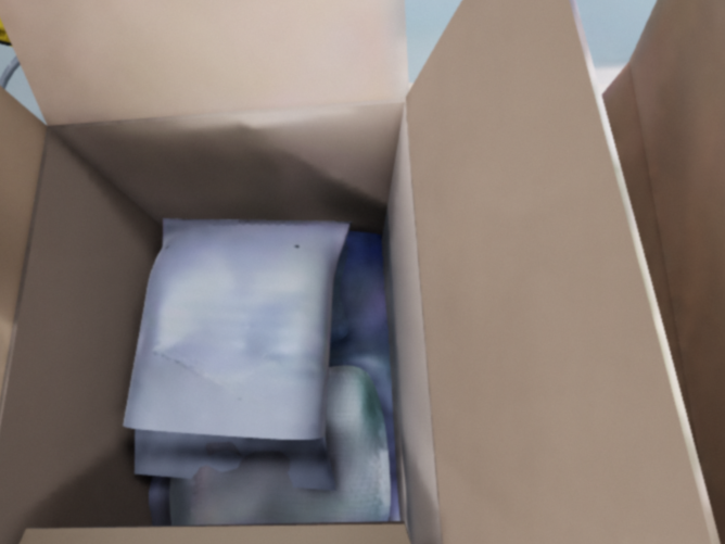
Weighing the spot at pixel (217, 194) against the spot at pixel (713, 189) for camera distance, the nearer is the spot at pixel (713, 189).
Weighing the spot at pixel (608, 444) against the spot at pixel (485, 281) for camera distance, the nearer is the spot at pixel (608, 444).
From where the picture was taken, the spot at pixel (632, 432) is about 16 cm away.
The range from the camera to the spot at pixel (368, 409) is 52 cm.
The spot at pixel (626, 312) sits 17 cm from the camera.
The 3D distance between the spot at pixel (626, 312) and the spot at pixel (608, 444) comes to 6 cm.
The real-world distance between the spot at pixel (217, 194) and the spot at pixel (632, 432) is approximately 53 cm.
